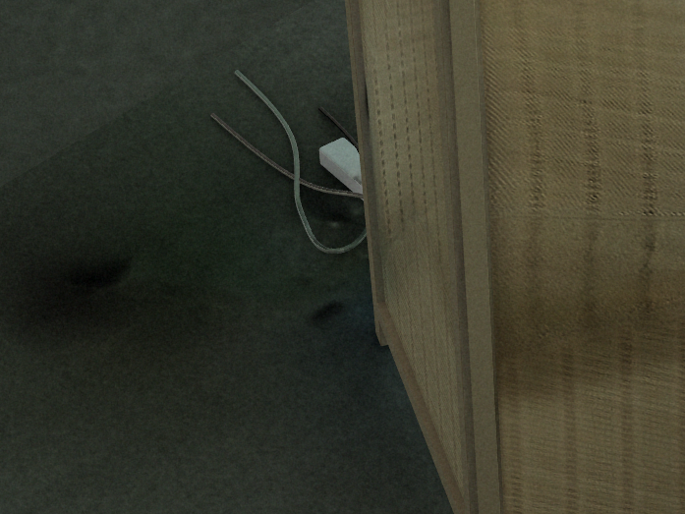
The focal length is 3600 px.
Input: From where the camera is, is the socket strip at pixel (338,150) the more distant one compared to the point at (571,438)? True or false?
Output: true
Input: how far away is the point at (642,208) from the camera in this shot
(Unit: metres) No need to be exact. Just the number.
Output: 3.9
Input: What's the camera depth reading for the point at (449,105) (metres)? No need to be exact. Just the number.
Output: 3.9
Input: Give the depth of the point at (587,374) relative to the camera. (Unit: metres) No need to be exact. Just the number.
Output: 4.1
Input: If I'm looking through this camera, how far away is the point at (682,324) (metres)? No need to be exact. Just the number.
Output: 4.0
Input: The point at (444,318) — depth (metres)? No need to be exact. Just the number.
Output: 4.3
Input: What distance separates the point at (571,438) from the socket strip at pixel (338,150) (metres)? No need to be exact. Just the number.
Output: 0.9
